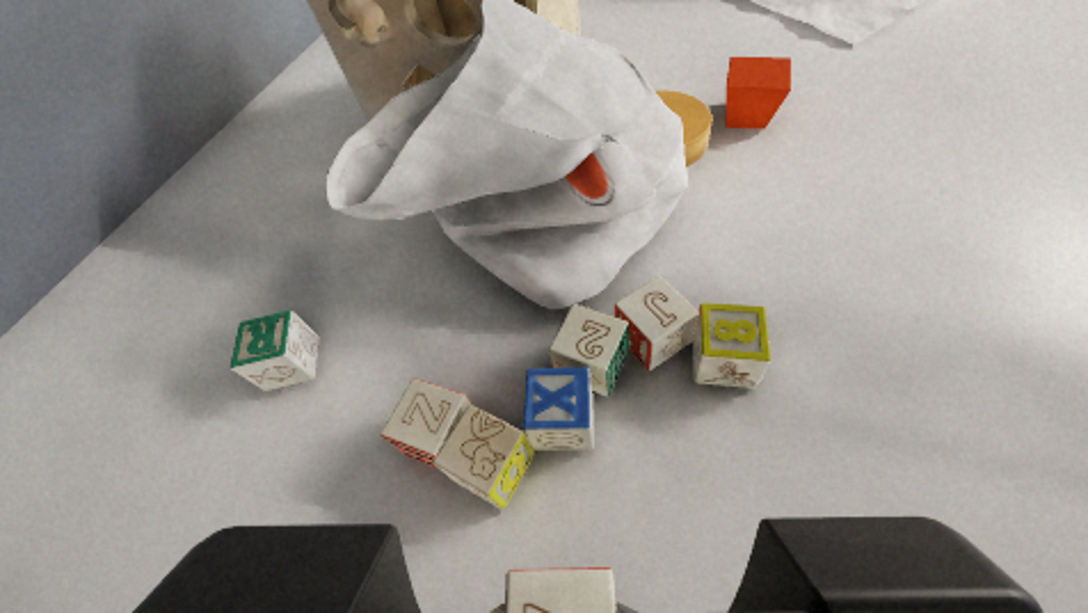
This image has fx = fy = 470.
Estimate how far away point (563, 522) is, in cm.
21.1
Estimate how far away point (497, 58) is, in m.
0.231
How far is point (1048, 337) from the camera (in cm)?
23.0
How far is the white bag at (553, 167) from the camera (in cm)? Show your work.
Real size ≈ 16.3 cm
Edge pixels: (402, 92), (662, 222)
Size in the image = √((662 - 402)² + (222 - 92)²) = 291 px
Distance from the camera = focal length · real size / size in the image = 470 · 16.3 / 291 = 26.3 cm
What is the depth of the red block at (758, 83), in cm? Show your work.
Real size ≈ 4.9 cm
Edge pixels: (756, 127), (760, 57)
Size in the image = √((760 - 756)² + (127 - 57)²) = 70 px
Distance from the camera = focal length · real size / size in the image = 470 · 4.9 / 70 = 32.9 cm
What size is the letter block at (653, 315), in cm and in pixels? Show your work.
Real size ≈ 3.9 cm
Edge pixels: (637, 290), (678, 352)
Size in the image = √((678 - 637)² + (352 - 290)²) = 74 px
